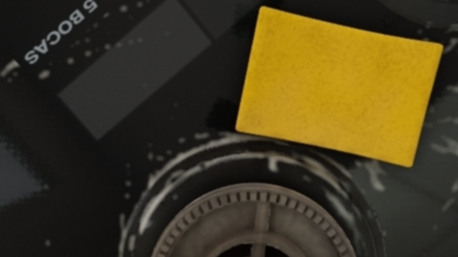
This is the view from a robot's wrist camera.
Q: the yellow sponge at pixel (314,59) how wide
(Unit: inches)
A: 3.0 in
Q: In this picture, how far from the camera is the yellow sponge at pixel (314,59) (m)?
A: 0.188 m
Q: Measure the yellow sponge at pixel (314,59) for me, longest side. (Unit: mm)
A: 117 mm
